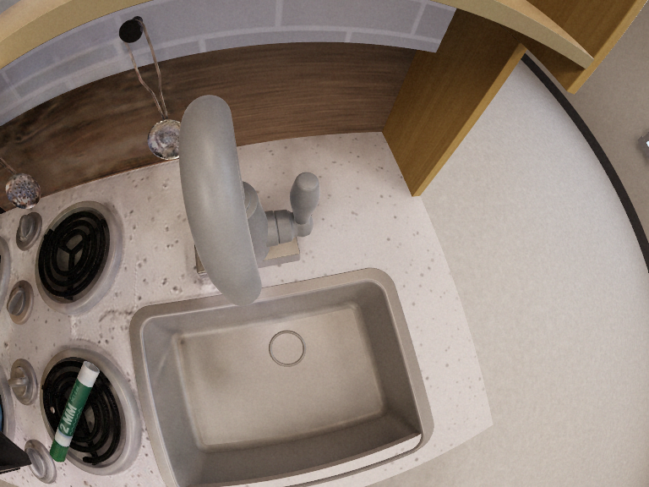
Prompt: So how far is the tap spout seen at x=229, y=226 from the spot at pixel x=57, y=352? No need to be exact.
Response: 0.30 metres

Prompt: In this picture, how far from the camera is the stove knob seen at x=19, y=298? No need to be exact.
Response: 0.19 metres

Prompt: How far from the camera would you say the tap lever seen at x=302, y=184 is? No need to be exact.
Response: 0.18 metres

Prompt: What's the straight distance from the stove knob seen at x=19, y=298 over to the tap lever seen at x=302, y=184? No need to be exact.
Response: 0.35 metres

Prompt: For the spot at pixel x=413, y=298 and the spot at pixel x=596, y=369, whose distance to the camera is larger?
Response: the spot at pixel x=596, y=369

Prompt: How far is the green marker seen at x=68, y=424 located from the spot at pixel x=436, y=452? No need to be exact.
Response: 0.35 metres

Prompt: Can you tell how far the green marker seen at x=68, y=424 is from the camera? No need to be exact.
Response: 0.14 metres

